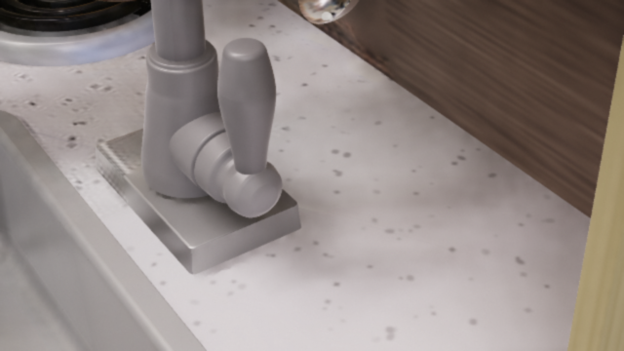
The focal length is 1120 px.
**how far is it point (581, 291) to the tap lever at pixel (248, 105)
(Unit: cm)**
Approx. 14.1 centimetres.

**Is distance camera to the tap lever at pixel (248, 105) smaller than 19 centimetres?**
No.

**From this vantage point, how far off is point (388, 252)? (Unit: cm)**
Approx. 46.9 centimetres.

